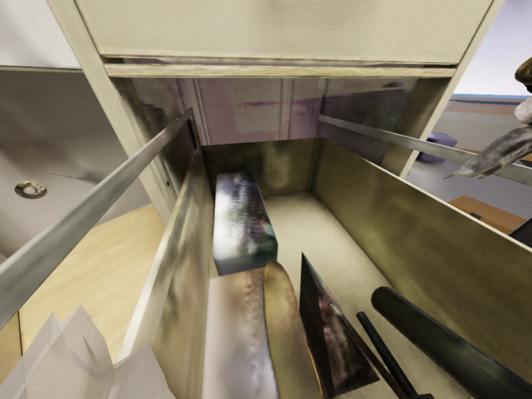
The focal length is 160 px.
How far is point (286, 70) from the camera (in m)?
0.151
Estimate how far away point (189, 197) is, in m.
0.243
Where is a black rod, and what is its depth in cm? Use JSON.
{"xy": [433, 335], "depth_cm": 7.3}
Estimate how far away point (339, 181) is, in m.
0.390
